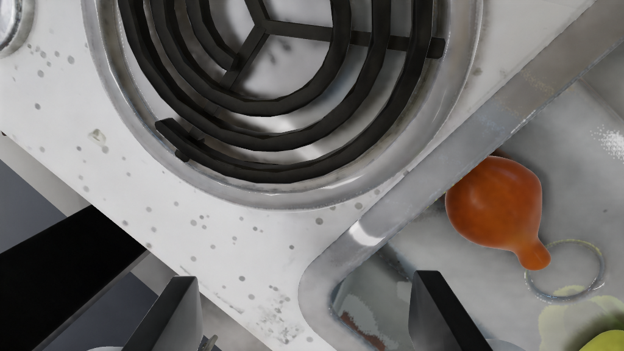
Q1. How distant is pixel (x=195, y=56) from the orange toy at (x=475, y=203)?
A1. 0.137 m

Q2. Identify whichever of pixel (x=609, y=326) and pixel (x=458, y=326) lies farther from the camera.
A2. pixel (x=609, y=326)

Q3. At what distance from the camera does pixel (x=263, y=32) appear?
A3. 0.111 m

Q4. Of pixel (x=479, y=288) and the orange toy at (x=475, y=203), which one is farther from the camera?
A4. pixel (x=479, y=288)

